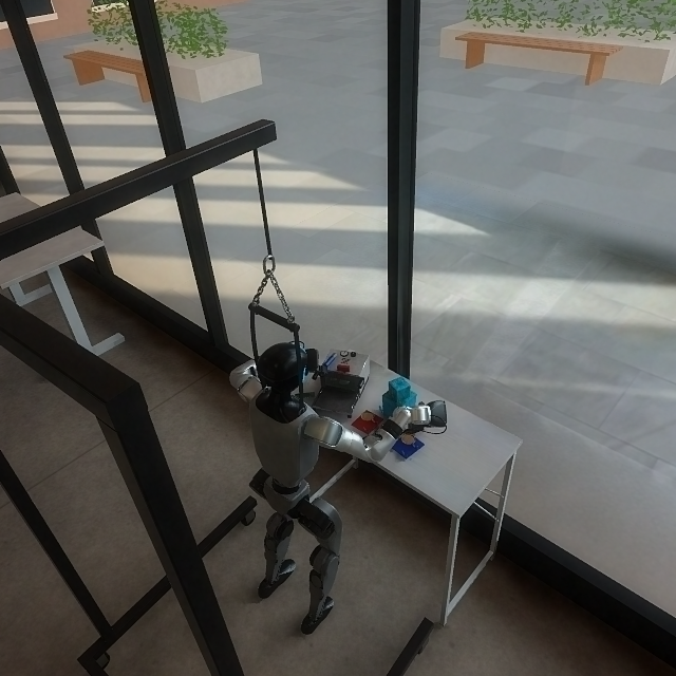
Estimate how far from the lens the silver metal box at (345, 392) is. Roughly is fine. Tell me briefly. 2.2 m, roughly.
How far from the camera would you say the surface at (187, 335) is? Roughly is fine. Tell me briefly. The depth is 3.6 m.
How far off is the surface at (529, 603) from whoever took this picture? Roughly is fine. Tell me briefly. Somewhere near 2.3 m.
